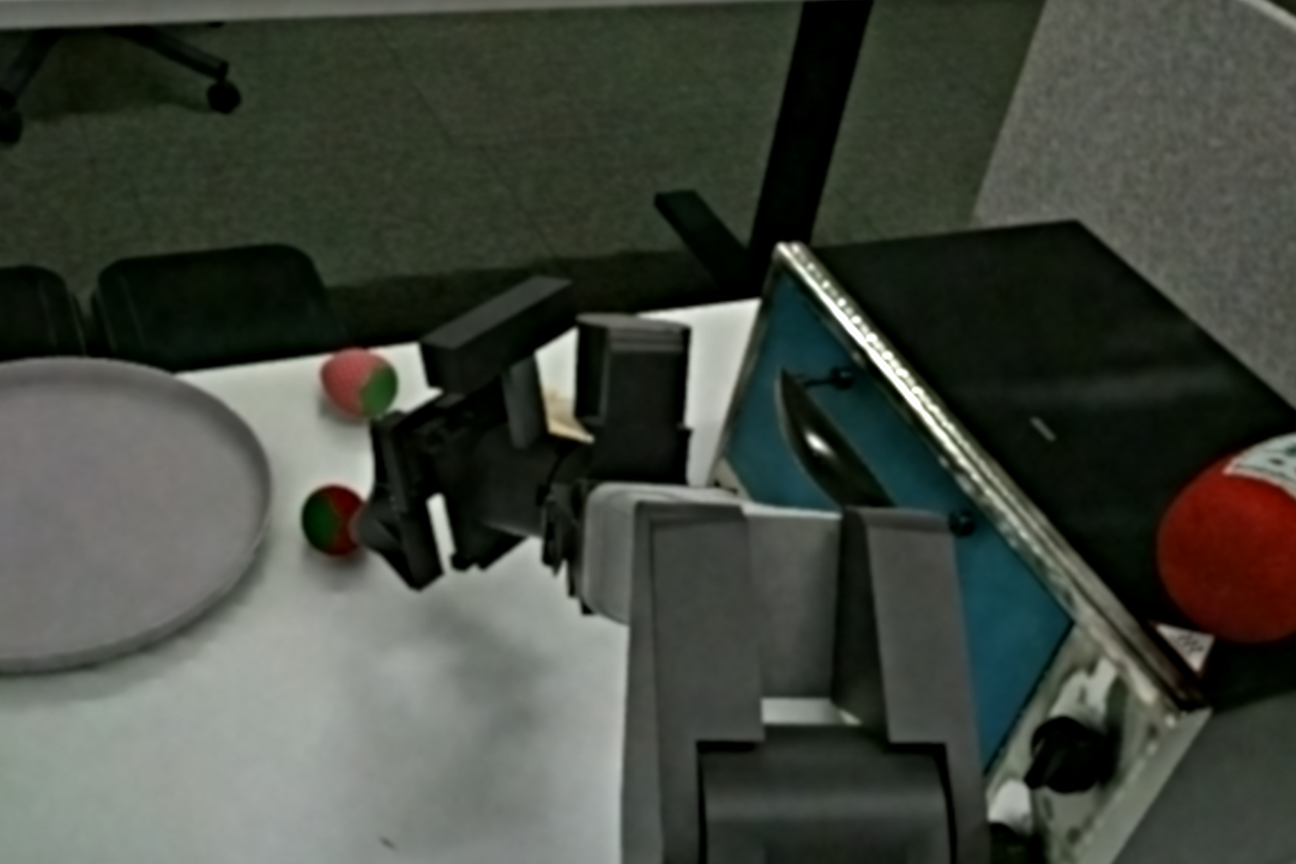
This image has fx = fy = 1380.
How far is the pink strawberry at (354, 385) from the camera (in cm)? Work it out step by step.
True span ≈ 5.2 cm
Opposite edges: (321, 385), (398, 385)
Apparent span = 398 - 321 = 77 px
Distance = focal length · true span / apparent span = 1380 · 5.2 / 77 = 93.2 cm
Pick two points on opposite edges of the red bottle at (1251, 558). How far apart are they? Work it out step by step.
True span ≈ 9.0 cm
Opposite edges: (1251, 445), (1251, 642)
Apparent span = 642 - 445 = 197 px
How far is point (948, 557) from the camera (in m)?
0.396
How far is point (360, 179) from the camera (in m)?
2.346
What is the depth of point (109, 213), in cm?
216.2
